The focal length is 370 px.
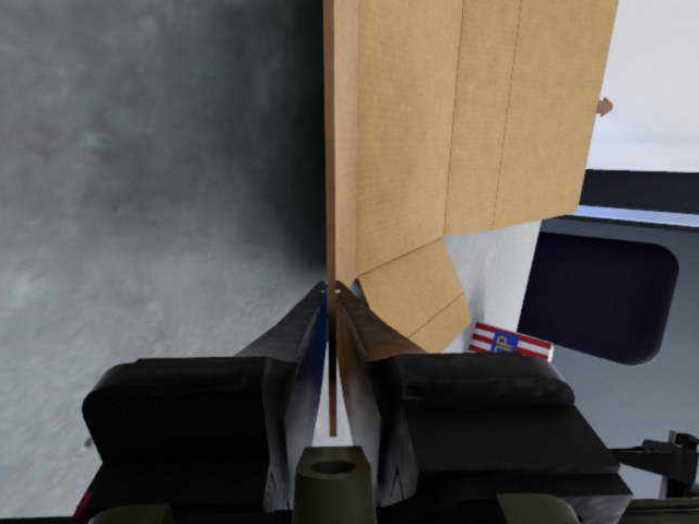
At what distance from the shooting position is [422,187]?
1.071 feet

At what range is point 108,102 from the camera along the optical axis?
0.419 feet

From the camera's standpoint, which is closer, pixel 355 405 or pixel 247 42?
pixel 355 405

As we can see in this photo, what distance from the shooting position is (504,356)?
0.203 feet

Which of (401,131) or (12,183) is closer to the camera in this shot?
(12,183)

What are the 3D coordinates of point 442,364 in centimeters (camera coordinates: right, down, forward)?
(1.5, 1.7, 6.0)

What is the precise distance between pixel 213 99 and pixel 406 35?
0.170 m

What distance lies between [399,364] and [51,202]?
0.128m

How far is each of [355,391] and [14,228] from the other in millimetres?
118

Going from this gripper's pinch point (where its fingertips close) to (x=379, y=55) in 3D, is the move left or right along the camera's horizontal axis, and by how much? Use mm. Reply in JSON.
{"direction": "right", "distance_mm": 27}

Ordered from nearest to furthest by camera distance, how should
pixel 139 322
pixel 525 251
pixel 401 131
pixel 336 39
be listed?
pixel 139 322
pixel 336 39
pixel 401 131
pixel 525 251

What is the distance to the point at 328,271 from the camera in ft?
0.345

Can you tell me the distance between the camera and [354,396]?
9.7cm

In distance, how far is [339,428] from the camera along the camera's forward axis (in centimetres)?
29.6

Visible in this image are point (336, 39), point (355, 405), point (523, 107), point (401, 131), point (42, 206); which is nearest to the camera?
point (355, 405)

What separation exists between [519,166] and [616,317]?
4.559ft

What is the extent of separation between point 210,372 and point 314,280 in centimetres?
18.0

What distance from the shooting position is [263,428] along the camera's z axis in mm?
60

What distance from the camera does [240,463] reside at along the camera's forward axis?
62mm

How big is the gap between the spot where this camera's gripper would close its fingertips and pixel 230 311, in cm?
7.4

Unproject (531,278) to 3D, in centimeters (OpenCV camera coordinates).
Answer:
(81.4, 7.6, 167.6)

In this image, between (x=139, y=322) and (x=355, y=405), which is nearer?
(x=355, y=405)

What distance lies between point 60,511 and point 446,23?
15.23 inches

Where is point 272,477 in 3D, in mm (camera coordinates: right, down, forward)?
(-14, 39, 65)

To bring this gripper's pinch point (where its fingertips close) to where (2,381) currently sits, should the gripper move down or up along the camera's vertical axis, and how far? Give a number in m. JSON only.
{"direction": "down", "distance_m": 0.026}

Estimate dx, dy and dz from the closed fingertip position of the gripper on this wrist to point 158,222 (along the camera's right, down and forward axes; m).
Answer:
(-0.071, -0.030, 0.011)

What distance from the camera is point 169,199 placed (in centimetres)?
15.2
